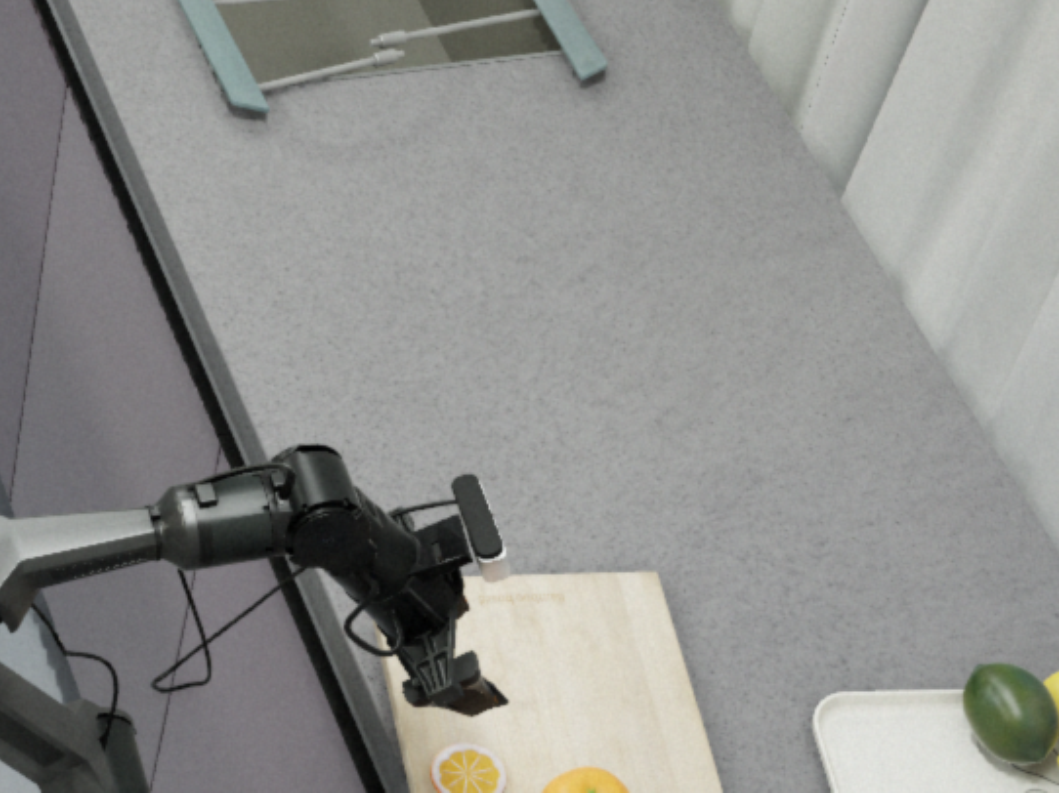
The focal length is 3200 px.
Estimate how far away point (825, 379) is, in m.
2.726
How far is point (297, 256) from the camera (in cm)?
271.7
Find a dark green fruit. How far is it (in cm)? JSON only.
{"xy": [1026, 731], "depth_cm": 242.3}
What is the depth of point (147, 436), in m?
2.890
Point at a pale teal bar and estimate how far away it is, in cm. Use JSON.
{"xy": [210, 24], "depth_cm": 288.4}
